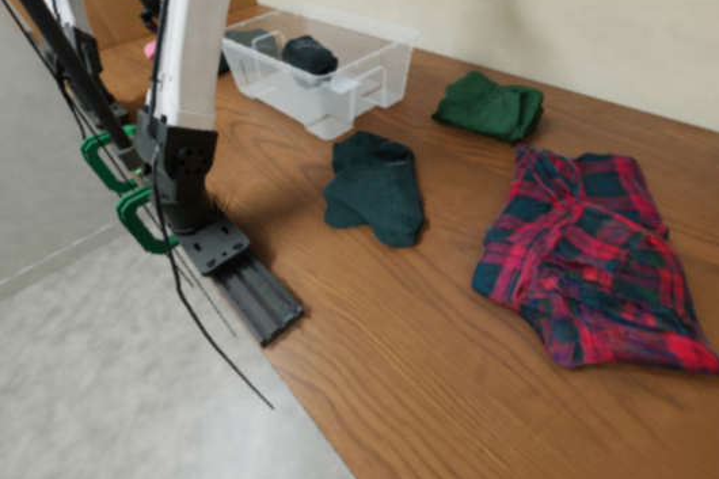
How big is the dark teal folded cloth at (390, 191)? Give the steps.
True span ≈ 13.8 cm
Endpoints: (335, 174), (421, 202)
Span in pixels = sqrt((421 - 335)^2 + (202 - 174)^2) = 90 px
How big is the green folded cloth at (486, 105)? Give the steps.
True span ≈ 17.3 cm
Endpoints: (444, 93), (538, 121)
Span in pixels = sqrt((538 - 444)^2 + (121 - 93)^2) = 98 px
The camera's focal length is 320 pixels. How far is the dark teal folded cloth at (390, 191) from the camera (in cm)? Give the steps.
Distance = focal length * true span / span in pixels = 320 * 13.8 / 90 = 49.1 cm
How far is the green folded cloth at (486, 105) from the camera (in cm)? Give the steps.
Distance = focal length * true span / span in pixels = 320 * 17.3 / 98 = 56.5 cm
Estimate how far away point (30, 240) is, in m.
1.28
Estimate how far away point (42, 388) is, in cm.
106.5
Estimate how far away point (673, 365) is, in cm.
29.0
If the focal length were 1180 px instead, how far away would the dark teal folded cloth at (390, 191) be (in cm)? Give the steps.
Distance = focal length * true span / span in pixels = 1180 * 13.8 / 90 = 180.9 cm
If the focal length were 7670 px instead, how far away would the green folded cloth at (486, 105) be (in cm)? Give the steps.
Distance = focal length * true span / span in pixels = 7670 * 17.3 / 98 = 1354.0 cm
